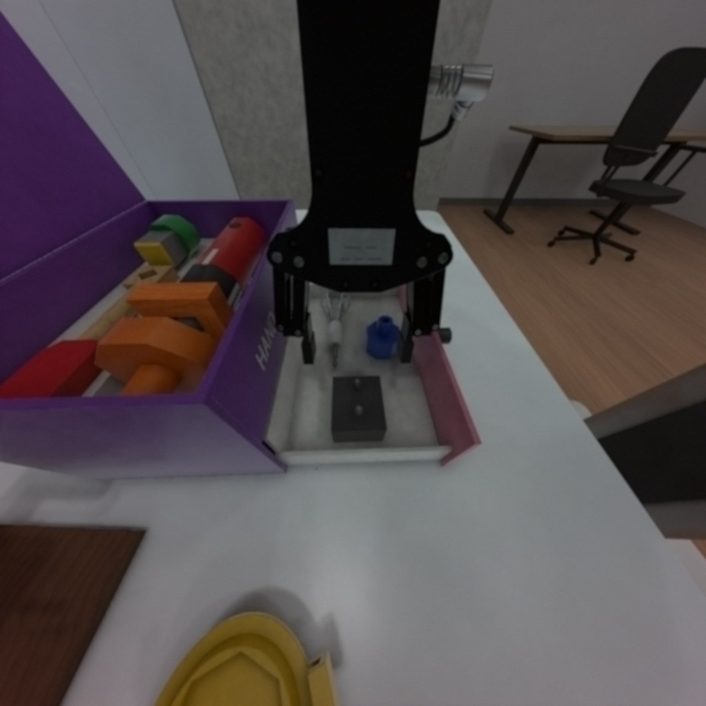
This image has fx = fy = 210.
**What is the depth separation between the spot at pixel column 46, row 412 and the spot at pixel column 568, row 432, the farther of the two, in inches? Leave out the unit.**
4.5

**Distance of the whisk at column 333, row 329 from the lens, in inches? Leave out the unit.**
9.0

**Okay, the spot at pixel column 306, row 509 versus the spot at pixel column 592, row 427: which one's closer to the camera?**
spot at pixel column 306, row 509

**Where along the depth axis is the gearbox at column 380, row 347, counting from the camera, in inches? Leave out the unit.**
8.2

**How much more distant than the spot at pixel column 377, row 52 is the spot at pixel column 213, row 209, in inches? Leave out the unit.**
5.6

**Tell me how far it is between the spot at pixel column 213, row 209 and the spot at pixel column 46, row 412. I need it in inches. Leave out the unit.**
8.4

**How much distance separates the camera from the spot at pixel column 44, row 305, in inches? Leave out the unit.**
5.2

